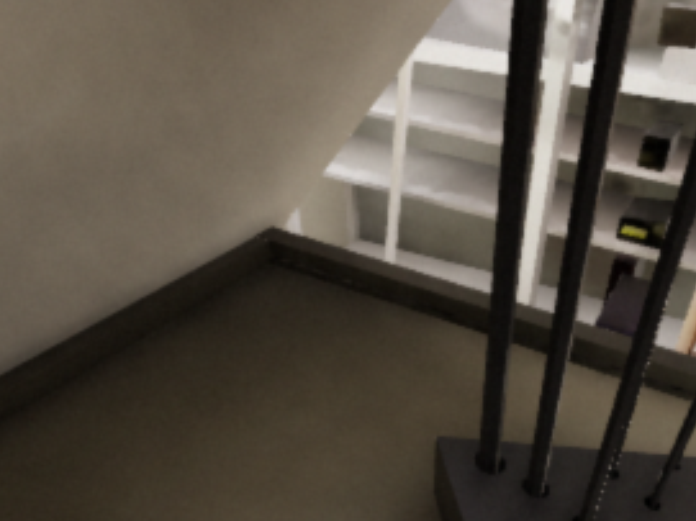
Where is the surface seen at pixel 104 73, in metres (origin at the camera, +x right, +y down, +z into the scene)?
(-0.070, -0.055, 0.218)

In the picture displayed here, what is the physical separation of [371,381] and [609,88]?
25.0cm

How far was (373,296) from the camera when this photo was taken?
0.442 meters

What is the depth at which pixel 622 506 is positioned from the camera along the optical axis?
0.738 feet

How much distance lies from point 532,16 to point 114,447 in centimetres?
28.6

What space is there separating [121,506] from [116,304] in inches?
5.74

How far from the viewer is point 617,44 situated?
138 millimetres

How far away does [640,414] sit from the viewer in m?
0.311

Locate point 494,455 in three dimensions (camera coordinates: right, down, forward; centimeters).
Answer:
(6.4, 8.5, 23.7)

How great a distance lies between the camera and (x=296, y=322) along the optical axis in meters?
0.419

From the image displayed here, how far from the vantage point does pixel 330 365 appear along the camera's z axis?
374 millimetres

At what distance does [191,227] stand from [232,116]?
102mm

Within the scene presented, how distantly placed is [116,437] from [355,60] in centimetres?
23.7

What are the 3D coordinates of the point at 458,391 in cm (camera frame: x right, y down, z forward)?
(6.8, 8.0, 34.3)

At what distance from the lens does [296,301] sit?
44.2 centimetres

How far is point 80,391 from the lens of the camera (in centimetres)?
36.9

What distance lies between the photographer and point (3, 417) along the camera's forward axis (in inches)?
13.84
